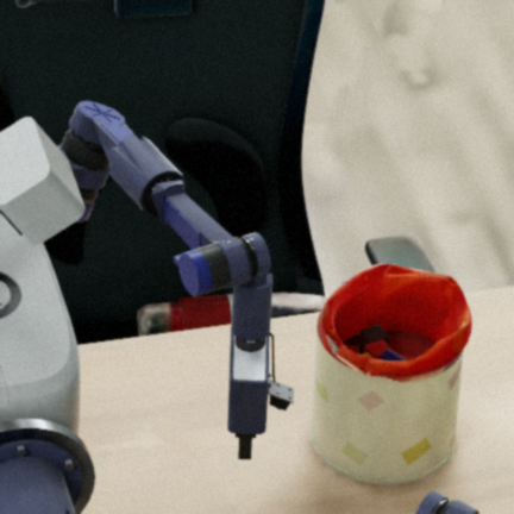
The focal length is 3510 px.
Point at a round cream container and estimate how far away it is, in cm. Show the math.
Location: (415, 421)
Edges: (373, 483), (402, 266)
Size in the image = √((402 − 373)² + (483 − 266)²) = 219 px
Real size ≈ 27.9 cm
Distance = focal length × real size ÷ size in the image = 3510 × 27.9 ÷ 219 = 447.2 cm
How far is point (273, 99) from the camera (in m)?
5.097
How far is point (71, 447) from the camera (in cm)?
362.0
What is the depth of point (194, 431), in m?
4.543
